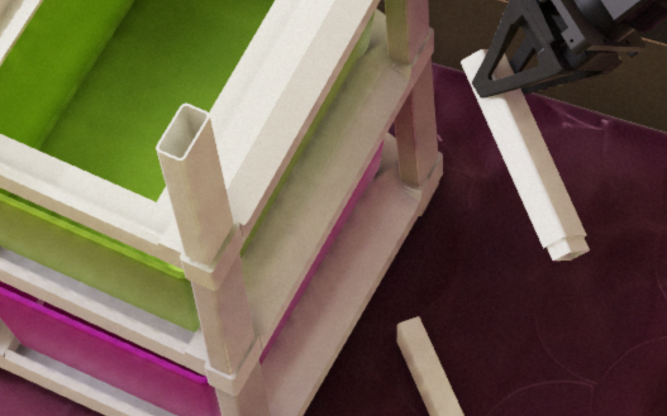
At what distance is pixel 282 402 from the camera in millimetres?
1909

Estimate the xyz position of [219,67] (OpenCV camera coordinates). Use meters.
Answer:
(-0.092, -0.113, 1.878)

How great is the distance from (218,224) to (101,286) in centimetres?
23.9

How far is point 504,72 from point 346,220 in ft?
1.105

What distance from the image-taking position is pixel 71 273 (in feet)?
5.836

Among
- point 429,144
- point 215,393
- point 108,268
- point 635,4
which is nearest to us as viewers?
point 635,4

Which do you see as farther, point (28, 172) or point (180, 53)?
point (180, 53)

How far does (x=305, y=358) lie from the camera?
192.8 cm

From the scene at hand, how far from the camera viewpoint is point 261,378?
1.799 meters

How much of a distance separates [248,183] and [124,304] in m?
0.216

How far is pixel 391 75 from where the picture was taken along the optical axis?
185.6cm

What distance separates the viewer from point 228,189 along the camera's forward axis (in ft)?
5.267

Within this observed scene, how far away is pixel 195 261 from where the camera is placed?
1.583 meters

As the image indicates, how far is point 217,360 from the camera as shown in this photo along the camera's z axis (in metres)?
1.720

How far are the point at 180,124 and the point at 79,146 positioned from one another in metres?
0.394

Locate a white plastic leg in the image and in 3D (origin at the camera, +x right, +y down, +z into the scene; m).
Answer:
(556, 208), at (0.158, 0.000, 1.665)

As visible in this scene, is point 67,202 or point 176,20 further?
point 176,20

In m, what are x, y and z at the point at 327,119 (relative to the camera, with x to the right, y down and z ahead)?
(-0.005, -0.070, 1.835)
